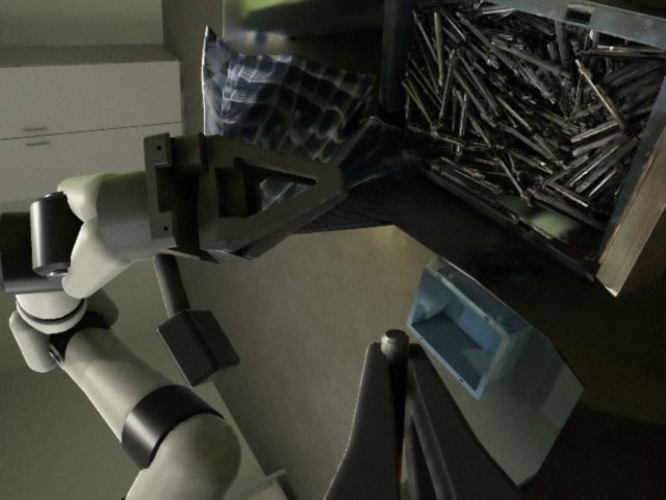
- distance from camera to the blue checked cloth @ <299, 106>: 575 millimeters
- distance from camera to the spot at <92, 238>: 324 millimeters
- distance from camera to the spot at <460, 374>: 1768 millimeters
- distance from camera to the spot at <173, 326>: 308 millimeters
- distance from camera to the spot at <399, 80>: 562 millimeters
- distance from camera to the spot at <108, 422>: 559 millimeters
